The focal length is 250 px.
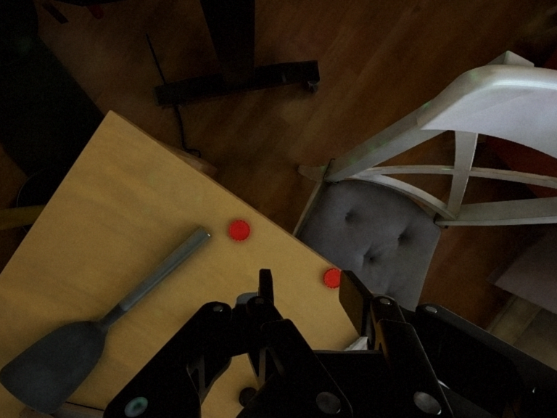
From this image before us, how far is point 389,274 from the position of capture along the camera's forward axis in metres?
0.700

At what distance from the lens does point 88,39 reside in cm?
98.0

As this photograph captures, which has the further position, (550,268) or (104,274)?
(550,268)

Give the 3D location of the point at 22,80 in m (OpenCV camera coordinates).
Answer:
(-1.013, -0.508, 0.968)

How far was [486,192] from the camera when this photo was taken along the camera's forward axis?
4.084 ft

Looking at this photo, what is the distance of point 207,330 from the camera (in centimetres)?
9.5

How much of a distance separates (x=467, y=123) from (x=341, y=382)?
1.097ft

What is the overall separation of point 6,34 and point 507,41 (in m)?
2.052

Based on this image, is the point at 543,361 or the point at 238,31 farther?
the point at 543,361

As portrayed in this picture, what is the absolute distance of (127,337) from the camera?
38.5cm

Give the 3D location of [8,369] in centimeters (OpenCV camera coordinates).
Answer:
(-36.4, 21.5, 33.0)

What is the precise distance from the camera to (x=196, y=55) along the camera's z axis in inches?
40.62

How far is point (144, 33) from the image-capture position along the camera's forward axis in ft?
3.283

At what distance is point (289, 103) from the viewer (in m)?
1.095

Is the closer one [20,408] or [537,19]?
[20,408]

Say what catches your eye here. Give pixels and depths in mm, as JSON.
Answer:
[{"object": "black spatula", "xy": [55, 370], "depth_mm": 348}]

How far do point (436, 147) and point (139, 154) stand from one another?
1262mm

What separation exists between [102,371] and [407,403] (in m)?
0.489
